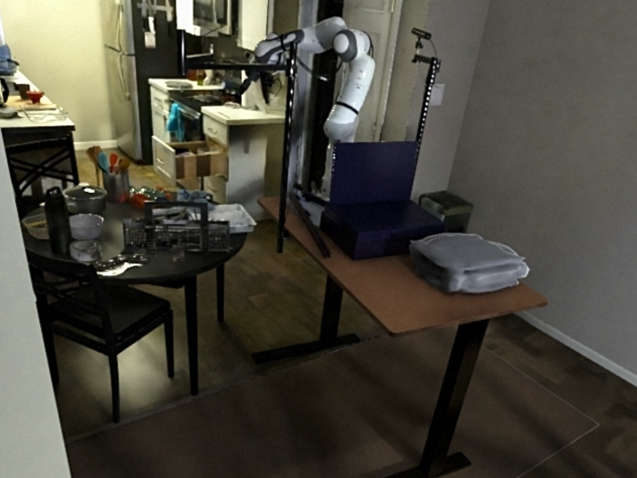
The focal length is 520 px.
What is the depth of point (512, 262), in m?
1.908
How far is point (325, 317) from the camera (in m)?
2.966
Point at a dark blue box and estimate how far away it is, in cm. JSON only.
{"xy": [385, 170], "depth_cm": 217.2}
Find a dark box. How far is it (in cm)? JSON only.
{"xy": [342, 236], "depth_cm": 204.5}
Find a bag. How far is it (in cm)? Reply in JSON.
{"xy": [474, 275], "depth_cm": 180.5}
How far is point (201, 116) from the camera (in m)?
4.381
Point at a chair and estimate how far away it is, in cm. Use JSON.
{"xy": [113, 310], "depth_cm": 236.6}
